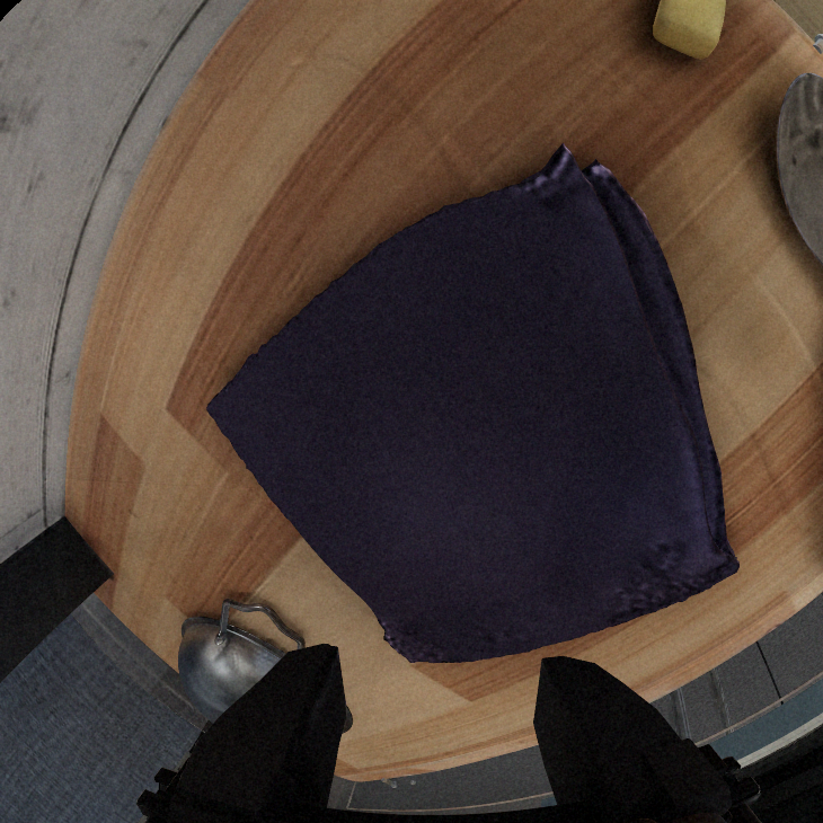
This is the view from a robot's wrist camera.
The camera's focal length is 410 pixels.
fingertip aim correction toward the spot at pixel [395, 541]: Left 1 cm, up 3 cm.
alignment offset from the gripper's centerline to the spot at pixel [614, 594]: Right 4 cm, up 2 cm.
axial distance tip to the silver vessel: 6 cm.
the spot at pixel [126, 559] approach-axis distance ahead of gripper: 8 cm.
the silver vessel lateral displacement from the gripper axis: Left 9 cm.
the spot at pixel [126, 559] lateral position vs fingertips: Left 15 cm.
